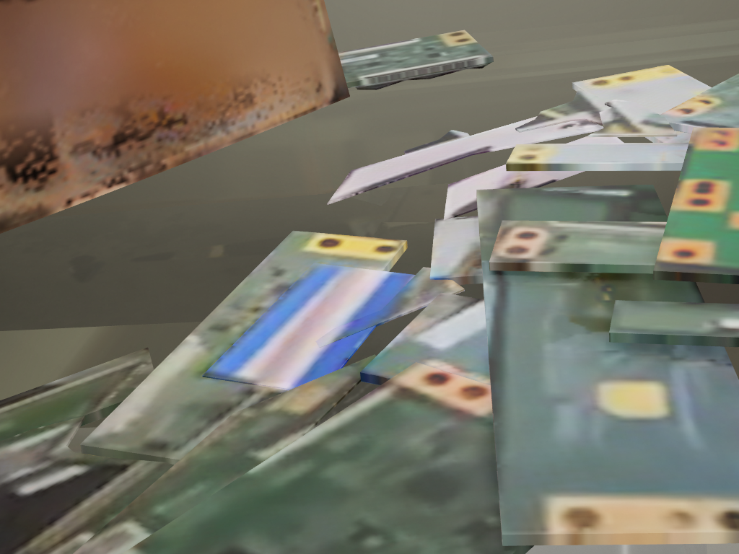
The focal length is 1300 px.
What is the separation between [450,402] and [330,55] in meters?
0.212

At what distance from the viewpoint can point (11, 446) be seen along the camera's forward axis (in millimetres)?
236

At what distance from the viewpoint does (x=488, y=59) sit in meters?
0.435

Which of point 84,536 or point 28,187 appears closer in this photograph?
point 84,536

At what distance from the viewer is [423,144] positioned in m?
0.363

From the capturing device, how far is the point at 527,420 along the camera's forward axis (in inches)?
8.36

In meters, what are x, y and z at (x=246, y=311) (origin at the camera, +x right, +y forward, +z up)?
(-0.026, 0.272, -0.007)

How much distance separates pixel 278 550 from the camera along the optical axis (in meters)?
0.189

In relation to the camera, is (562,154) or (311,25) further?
(311,25)

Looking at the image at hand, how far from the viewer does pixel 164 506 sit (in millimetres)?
209

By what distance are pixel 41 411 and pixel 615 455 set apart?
0.111 meters

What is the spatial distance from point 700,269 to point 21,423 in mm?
131

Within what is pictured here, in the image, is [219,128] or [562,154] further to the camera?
[219,128]

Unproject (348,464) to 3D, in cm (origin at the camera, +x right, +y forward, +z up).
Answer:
(-0.3, 20.9, -3.0)

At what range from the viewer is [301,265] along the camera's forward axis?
0.952ft

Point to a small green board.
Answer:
(376,70)

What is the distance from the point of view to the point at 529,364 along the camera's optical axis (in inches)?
9.06
